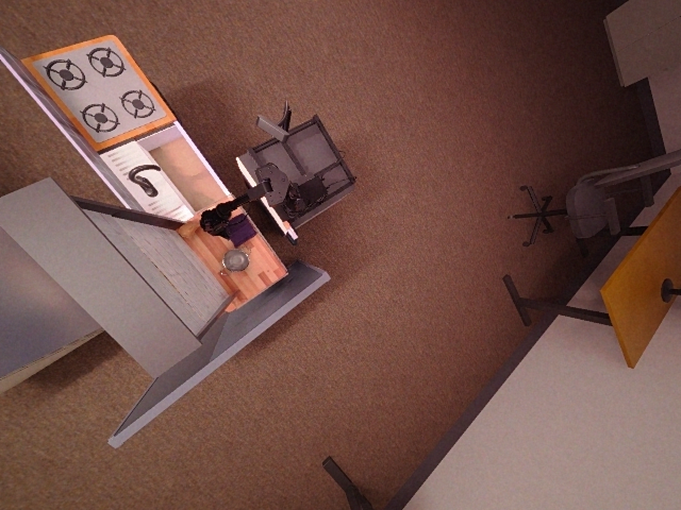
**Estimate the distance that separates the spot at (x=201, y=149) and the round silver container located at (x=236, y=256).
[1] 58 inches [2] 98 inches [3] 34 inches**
[3] 34 inches

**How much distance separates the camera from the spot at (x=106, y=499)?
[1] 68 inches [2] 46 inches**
[2] 46 inches

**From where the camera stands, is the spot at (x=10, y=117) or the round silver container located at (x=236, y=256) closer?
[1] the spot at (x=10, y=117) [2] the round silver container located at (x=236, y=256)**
[2] the round silver container located at (x=236, y=256)

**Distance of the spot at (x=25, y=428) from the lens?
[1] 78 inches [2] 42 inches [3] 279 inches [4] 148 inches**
[2] 42 inches

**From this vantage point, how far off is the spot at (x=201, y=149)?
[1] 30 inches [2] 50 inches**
[2] 50 inches

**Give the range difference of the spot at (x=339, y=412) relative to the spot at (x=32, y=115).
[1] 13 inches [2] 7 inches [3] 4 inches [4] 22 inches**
[4] 22 inches

